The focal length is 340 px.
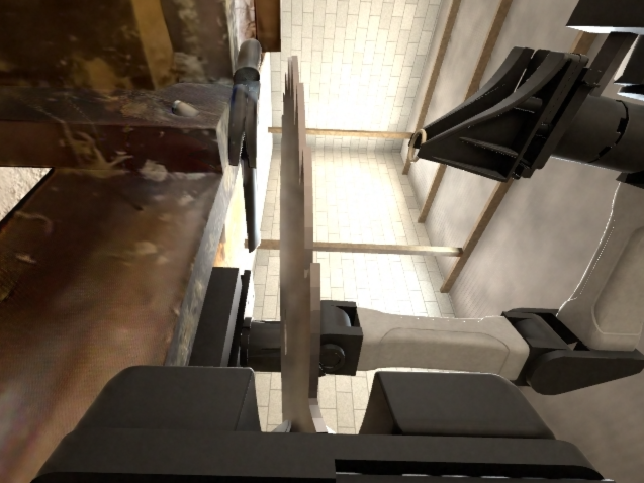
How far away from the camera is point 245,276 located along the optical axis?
1.510ft

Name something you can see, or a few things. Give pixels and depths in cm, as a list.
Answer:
- grey circular saw blade (310,337): 7.6 cm

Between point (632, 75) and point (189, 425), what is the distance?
0.417m

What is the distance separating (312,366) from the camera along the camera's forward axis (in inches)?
3.06

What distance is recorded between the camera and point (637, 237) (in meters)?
0.366

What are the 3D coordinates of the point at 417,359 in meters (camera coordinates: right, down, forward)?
(0.112, 0.142, 0.416)

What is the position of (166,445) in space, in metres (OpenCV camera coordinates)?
(-0.017, 0.022, 0.035)

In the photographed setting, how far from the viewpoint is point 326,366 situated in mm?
392

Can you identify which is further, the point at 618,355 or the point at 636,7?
the point at 618,355

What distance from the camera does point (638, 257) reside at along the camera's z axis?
1.209ft

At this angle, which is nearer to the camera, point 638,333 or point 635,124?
point 635,124

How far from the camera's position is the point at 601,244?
1.332 ft

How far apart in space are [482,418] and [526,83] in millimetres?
321

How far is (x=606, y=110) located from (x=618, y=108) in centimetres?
1.3

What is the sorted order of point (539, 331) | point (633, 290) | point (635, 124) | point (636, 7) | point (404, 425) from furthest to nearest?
point (539, 331) → point (633, 290) → point (635, 124) → point (636, 7) → point (404, 425)

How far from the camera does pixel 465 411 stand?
0.043 meters

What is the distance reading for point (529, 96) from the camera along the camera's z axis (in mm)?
281

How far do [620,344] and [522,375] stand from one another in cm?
10.8
